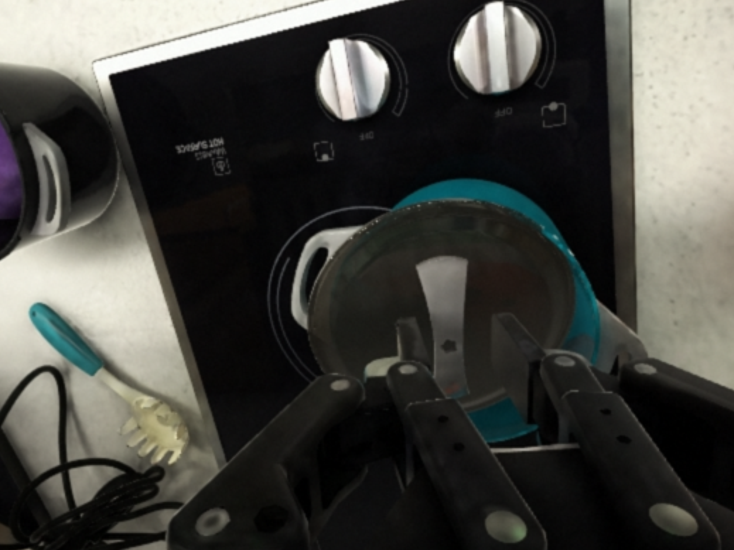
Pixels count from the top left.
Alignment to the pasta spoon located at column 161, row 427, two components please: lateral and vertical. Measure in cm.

Left 19.2 cm, down 15.8 cm

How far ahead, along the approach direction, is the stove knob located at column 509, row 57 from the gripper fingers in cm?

8.5 cm

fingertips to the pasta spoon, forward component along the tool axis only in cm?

17.8 cm

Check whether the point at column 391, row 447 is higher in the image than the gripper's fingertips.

No

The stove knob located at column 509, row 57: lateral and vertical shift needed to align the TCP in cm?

Right 3.9 cm, up 10.8 cm

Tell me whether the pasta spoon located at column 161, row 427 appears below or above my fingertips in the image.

Below

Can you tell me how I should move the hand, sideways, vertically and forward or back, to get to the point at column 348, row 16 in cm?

Left 3.9 cm, up 13.2 cm, forward 11.4 cm

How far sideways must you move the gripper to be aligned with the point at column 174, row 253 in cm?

Left 15.9 cm

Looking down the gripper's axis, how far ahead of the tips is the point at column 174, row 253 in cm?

15.6 cm

